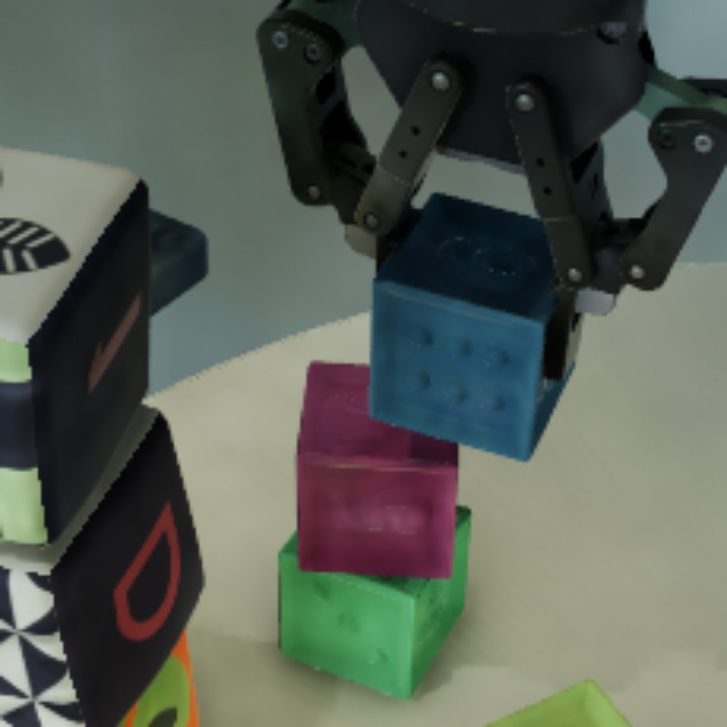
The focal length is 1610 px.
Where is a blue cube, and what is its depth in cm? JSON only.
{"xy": [488, 314], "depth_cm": 47.3}
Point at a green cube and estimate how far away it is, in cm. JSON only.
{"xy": [349, 636], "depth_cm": 59.9}
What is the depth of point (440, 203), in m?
0.516
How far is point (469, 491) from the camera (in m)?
0.696
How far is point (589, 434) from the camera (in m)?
0.731
